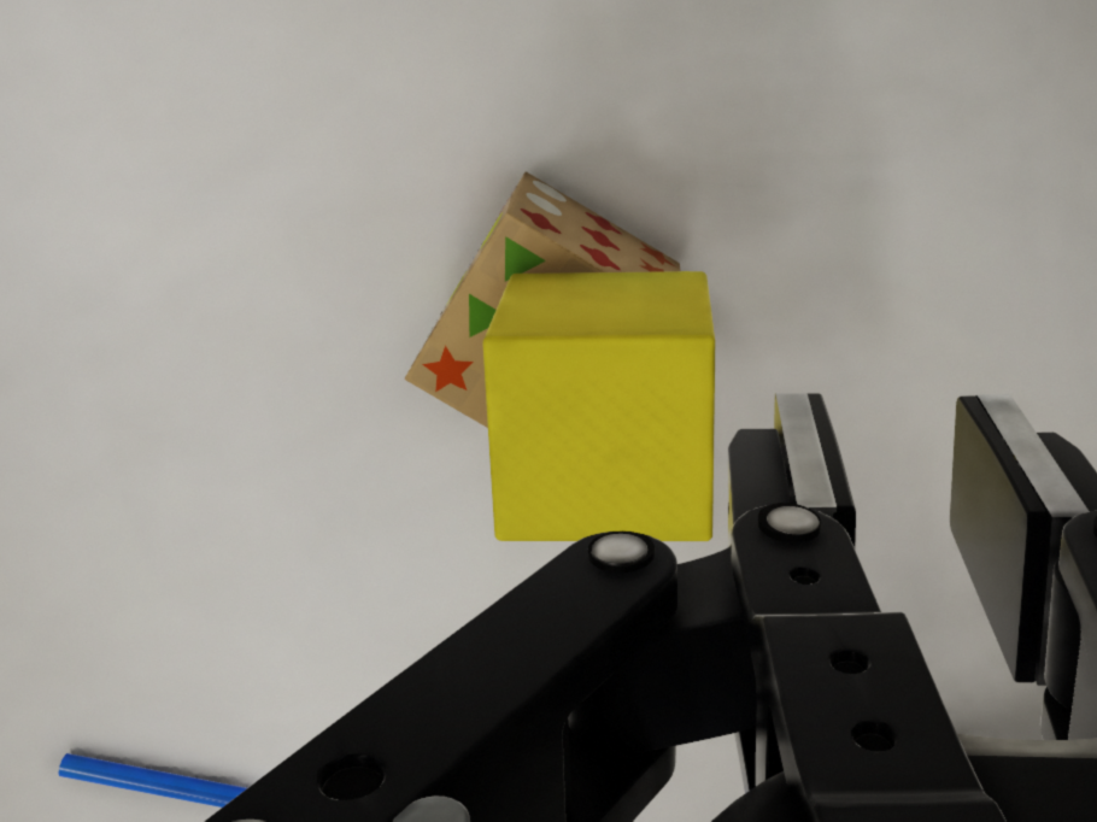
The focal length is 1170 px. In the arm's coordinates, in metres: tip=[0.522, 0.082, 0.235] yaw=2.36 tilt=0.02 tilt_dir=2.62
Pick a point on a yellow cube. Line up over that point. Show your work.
Yellow cube: pixel (626, 357)
Going straight down, the gripper lands at: (770, 192)
Error right in the image ≈ -0.040 m
Error up in the image ≈ -0.013 m
Image right, in the arm's axes = (cos(yaw), sin(yaw)) = (cos(2.36), sin(2.36)) = (-0.710, 0.704)
Image up, in the arm's axes = (-sin(yaw), cos(yaw)) = (-0.704, -0.710)
Move = error right * image right + error up * image up = -0.040 * (-0.710, 0.704) + (-0.013) * (-0.704, -0.710) = (0.038, -0.019) m
Target = tip + move = (0.522, 0.082) + (0.038, -0.019) = (0.560, 0.063) m
Distance to move = sqrt(0.038^2 + (-0.019)^2) = 0.042 m
Lined up before moving (within 0.02 m)? 0.042 >= 0.02, so no
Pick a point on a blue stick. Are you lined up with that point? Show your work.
Blue stick: pixel (138, 774)
Going straight down, the gripper lands at: (770, 192)
Error right in the image ≈ -0.219 m
Error up in the image ≈ -0.204 m
Image right, in the arm's axes = (cos(yaw), sin(yaw)) = (cos(2.36), sin(2.36)) = (-0.710, 0.704)
Image up, in the arm's axes = (-sin(yaw), cos(yaw)) = (-0.704, -0.710)
Move = error right * image right + error up * image up = -0.219 * (-0.710, 0.704) + (-0.204) * (-0.704, -0.710) = (0.299, -0.009) m
Target = tip + move = (0.522, 0.082) + (0.299, -0.009) = (0.821, 0.073) m
Distance to move = sqrt(0.299^2 + (-0.009)^2) = 0.299 m
Lined up (within 0.02 m)? 0.299 >= 0.02, so no
